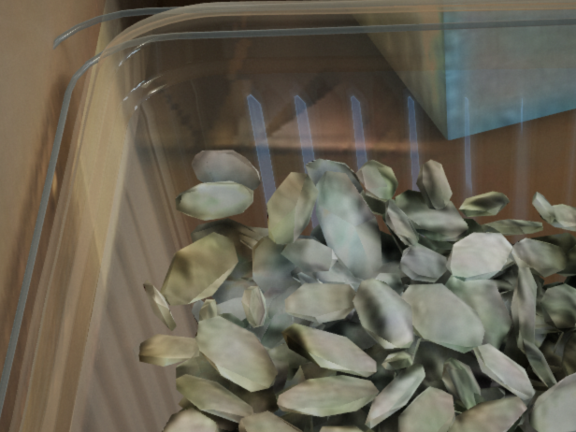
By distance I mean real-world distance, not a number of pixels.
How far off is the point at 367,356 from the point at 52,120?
8.3 cm
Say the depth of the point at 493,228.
51.9 cm
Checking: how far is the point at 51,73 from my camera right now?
51.8 cm
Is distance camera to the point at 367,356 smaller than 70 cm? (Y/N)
Y
